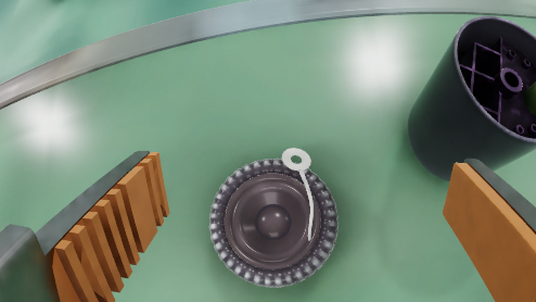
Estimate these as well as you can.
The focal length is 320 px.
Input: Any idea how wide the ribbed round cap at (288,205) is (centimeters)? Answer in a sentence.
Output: Side to side, the width of the ribbed round cap at (288,205) is about 5.9 centimeters.
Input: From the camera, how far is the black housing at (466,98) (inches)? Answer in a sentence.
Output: Along the camera's viewing axis, the black housing at (466,98) is 4.3 inches out.
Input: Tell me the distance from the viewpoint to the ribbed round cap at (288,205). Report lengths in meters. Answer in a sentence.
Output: Measured from the camera, the ribbed round cap at (288,205) is 0.151 meters away.
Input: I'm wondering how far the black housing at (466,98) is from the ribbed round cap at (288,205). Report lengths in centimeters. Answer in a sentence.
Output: The direct distance between the ribbed round cap at (288,205) and the black housing at (466,98) works out to 9.2 centimeters.
